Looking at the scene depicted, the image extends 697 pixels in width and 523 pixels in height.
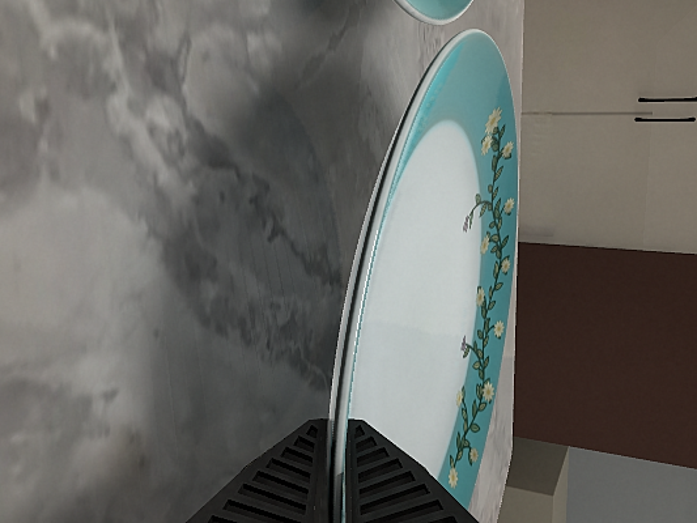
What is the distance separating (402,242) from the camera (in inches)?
7.82

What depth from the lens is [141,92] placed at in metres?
0.157

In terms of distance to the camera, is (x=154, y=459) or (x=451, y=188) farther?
(x=451, y=188)

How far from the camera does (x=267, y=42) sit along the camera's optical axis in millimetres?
201

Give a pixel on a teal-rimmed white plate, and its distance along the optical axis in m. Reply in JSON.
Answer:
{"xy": [464, 207], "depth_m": 0.262}

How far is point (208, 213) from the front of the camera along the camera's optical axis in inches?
7.18

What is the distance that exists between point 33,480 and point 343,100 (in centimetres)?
15.7

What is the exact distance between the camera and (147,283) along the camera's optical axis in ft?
0.536

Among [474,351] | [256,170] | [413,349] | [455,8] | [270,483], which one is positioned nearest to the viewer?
[270,483]

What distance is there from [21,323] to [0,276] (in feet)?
0.033

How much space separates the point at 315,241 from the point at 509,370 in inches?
13.32

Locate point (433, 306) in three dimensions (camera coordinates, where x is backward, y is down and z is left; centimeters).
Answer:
(-23.9, 1.5, -2.8)

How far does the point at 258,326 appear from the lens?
0.208 m

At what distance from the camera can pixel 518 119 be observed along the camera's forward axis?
0.497m

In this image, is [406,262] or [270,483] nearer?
[270,483]

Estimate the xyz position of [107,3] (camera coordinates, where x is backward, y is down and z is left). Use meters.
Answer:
(-0.146, -0.052, 0.049)

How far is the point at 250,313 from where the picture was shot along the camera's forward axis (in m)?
0.204
